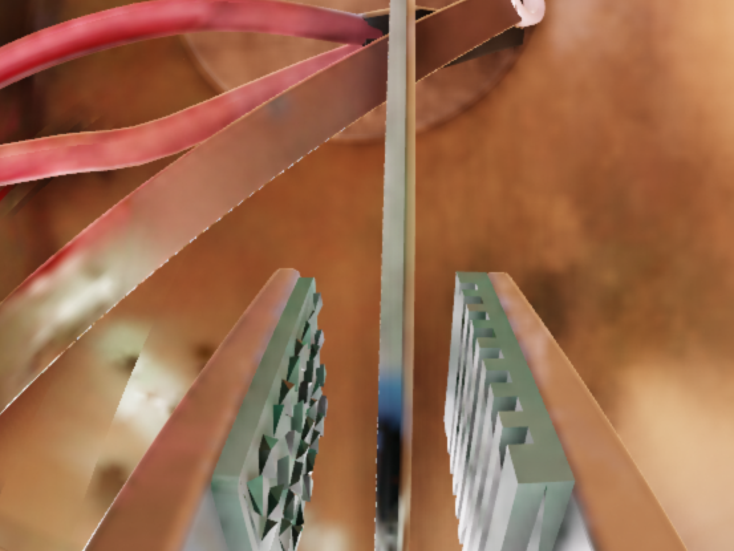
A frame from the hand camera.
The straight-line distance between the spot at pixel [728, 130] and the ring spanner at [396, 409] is 6.9 centimeters.
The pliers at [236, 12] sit 8.3 centimeters from the camera.
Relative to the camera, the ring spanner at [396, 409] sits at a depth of 6.9 centimeters.
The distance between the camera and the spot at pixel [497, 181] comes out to 12.5 centimeters.
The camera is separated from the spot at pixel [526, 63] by 13.6 centimeters.
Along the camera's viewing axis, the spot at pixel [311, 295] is 6.3 centimeters out.
